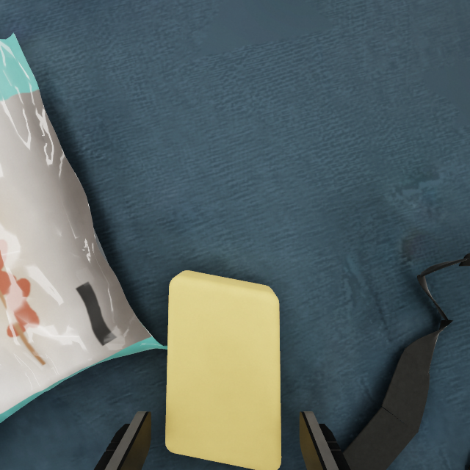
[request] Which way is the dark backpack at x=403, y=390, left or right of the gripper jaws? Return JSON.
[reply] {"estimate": "right"}
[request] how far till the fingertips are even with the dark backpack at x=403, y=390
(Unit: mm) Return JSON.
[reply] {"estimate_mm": 13}
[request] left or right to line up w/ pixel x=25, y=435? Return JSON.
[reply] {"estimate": "left"}
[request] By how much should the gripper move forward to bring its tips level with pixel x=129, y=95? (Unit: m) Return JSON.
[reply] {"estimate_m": 0.021}
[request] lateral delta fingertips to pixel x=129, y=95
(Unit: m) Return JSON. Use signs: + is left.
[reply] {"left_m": 0.069}
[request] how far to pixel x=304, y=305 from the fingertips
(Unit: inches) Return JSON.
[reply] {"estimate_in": 3.3}
